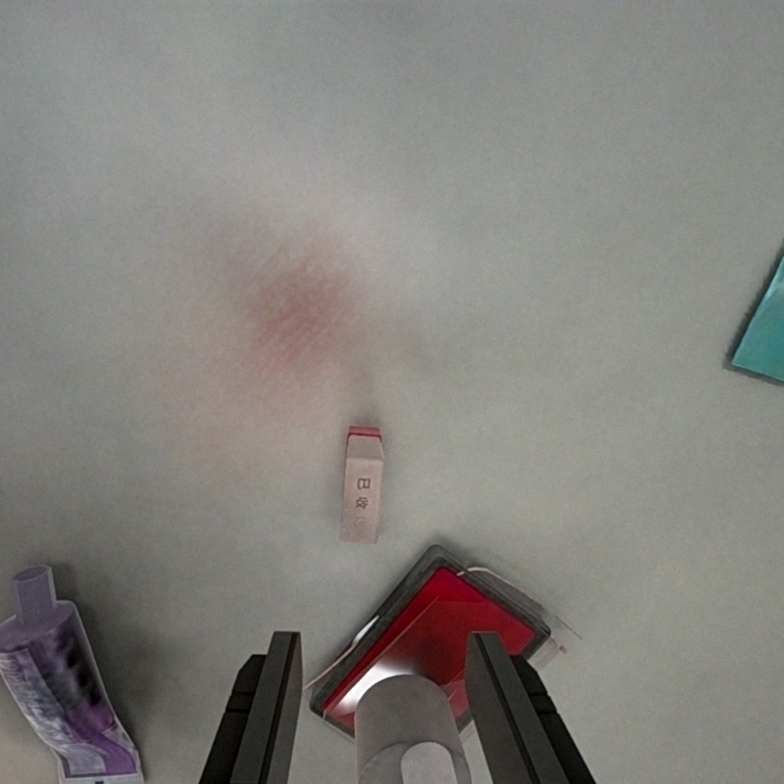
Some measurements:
> Fingertip proximity: the grey cylinder near (415, 718) or the purple toothpaste tube near (55, 698)?
the grey cylinder
> Camera-to-stamp near (364, 486) range, in meters?
0.143 m
> What is the remaining forward travel for the fingers to reach pixel (290, 197), in meters?
0.129 m
> Lateral shift needed to align the end effector with the stamp near (364, 486), in meters?
0.005 m left
> If the gripper were to line up with pixel (606, 539), would it shift left or right?
right
> Tell me which way, left or right, the TCP should go for pixel (174, 342).
left
> If I want the fingers aimed exactly at pixel (290, 197), how do I shift them without going forward, in meters?
0.040 m left and 0.148 m up
